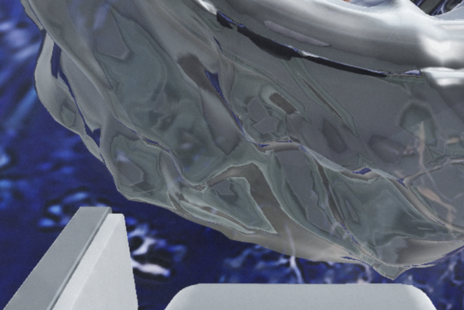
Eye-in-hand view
How far does the hand need to go straight ahead to be even with the waste bin at (275, 51)?
[A] 8 centimetres
[B] 3 centimetres
[C] 5 centimetres
[D] 2 centimetres
[D] 2 centimetres
Q: how far are the fingertips from point (272, 43)?
[A] 5 centimetres
[B] 2 centimetres
[A] 5 centimetres
Which way should you move, and how far in each direction, so you point directly at the waste bin at (275, 51)?
[A] left 1 centimetre, up 4 centimetres
[B] left 1 centimetre, down 4 centimetres
[A] left 1 centimetre, up 4 centimetres
